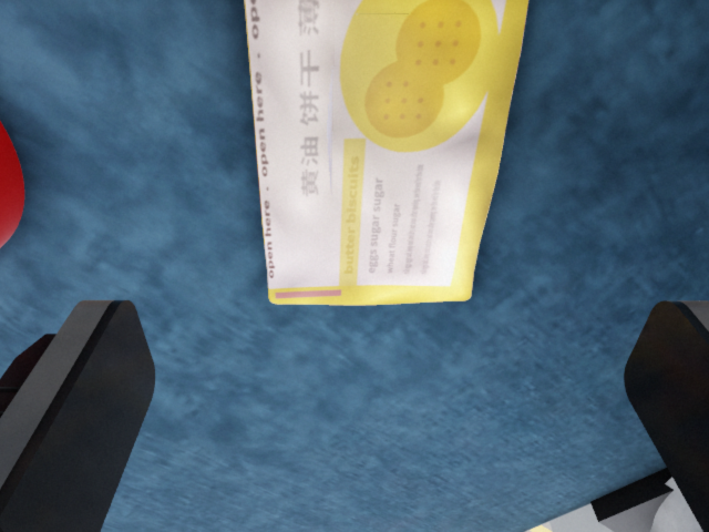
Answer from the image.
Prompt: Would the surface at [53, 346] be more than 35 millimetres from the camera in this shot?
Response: yes

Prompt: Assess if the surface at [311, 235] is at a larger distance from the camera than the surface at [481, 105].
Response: yes

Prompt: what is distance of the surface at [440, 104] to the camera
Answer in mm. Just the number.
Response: 154

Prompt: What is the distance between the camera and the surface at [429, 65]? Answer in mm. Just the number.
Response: 147

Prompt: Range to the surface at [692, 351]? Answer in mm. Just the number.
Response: 73

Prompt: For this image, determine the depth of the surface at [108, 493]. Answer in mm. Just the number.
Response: 72

